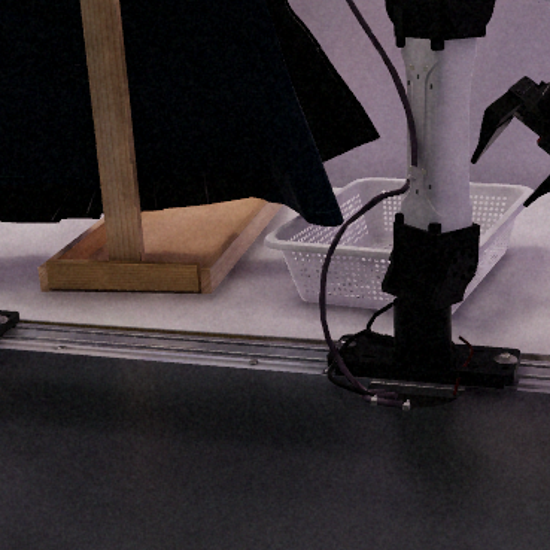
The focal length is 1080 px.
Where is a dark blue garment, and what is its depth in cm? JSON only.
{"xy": [175, 51], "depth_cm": 137.6}
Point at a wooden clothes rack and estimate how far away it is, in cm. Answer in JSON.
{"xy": [131, 257], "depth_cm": 142.5}
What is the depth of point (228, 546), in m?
0.834
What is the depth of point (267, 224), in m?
1.725
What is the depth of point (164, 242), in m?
1.637
